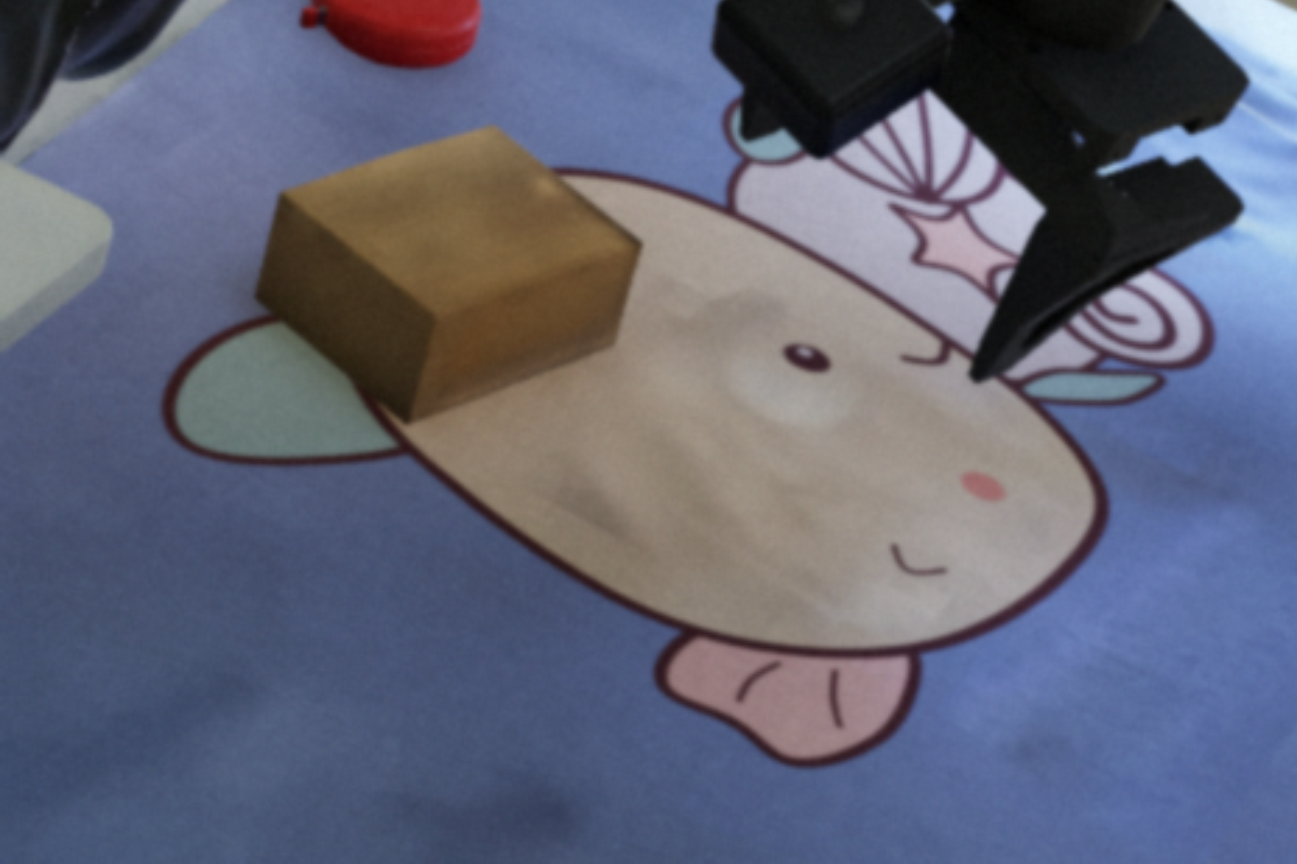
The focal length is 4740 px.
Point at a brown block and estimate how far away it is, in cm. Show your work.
Location: (403, 308)
Edges: (291, 327), (608, 215)
Apparent span = √((608 - 291)² + (327 - 215)²) = 336 px
Real span ≈ 9.5 cm
Depth = focal length × real span / apparent span = 4740 × 9.5 / 336 = 134.0 cm
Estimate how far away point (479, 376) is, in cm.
127.6
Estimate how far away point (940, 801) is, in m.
1.194
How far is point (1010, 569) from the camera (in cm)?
129.2
